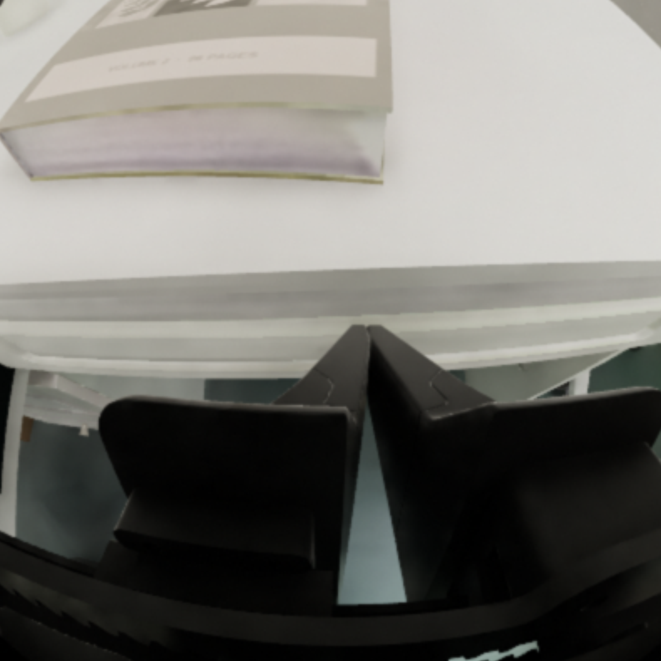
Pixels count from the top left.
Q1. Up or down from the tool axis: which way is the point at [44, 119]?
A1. up

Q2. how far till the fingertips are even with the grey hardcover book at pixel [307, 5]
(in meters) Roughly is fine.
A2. 0.09m

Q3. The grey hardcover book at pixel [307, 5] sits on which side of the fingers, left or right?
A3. left

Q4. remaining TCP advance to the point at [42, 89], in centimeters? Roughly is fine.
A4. 6cm

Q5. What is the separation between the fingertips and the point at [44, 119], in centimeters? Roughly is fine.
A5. 15cm

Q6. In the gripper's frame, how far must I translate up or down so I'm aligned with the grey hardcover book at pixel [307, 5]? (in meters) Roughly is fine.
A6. up 0.12m

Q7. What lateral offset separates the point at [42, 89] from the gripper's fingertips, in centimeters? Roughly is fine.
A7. left 14cm

